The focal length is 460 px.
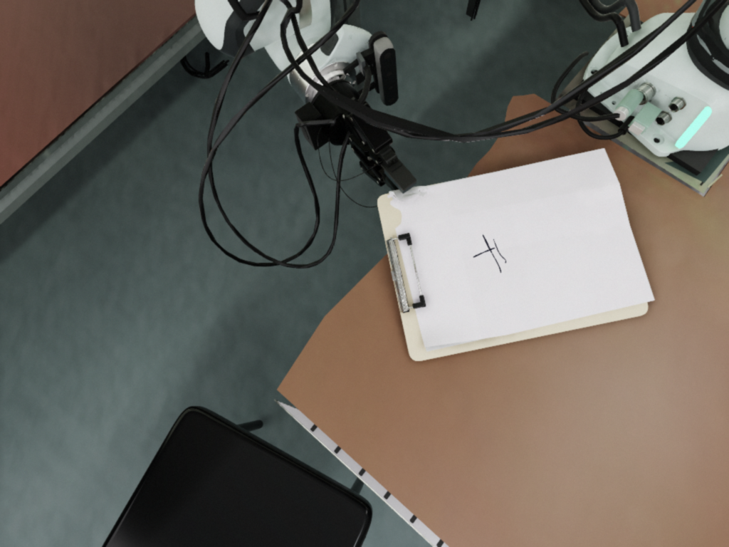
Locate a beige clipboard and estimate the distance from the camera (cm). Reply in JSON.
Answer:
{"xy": [411, 330], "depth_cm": 57.7}

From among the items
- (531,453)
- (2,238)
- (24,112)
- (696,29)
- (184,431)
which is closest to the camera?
(696,29)

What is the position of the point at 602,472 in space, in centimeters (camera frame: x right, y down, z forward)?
(27.7, 23.1, 53.0)

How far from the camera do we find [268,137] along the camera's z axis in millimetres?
1541

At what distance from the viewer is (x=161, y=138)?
1.56 meters

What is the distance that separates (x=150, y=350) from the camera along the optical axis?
1352mm

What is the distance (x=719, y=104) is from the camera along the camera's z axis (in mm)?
547

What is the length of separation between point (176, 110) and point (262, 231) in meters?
0.56

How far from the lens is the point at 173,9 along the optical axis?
0.75 meters

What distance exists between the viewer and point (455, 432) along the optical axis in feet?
1.80

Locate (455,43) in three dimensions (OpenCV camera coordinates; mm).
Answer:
(321, -813, 1615)

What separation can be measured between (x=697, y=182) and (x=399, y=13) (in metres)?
1.37

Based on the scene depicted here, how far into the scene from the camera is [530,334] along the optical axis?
573 millimetres

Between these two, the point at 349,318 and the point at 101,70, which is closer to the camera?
the point at 349,318

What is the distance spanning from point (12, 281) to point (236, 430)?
1.09 m

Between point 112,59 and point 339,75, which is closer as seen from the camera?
point 339,75

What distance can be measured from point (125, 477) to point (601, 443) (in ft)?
4.05

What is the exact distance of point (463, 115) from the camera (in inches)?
60.28
